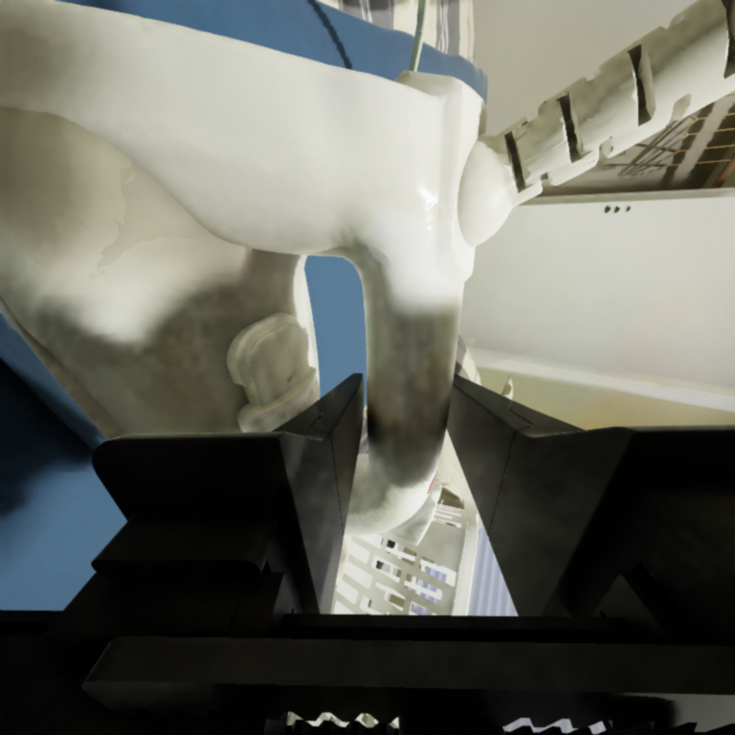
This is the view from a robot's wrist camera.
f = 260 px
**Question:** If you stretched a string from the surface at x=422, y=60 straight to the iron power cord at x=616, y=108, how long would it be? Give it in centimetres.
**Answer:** ~40.3 centimetres

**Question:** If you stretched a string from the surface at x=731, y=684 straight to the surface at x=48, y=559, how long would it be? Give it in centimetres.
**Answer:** ~17.9 centimetres

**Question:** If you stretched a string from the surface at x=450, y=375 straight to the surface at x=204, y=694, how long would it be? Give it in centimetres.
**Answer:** ~7.0 centimetres

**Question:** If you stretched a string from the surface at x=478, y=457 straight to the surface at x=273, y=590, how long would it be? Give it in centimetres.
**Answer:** ~5.9 centimetres

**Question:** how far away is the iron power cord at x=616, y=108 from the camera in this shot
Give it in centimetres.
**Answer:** Roughly 3.6 centimetres.

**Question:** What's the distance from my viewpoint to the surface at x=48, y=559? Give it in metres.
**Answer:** Around 0.100 metres.

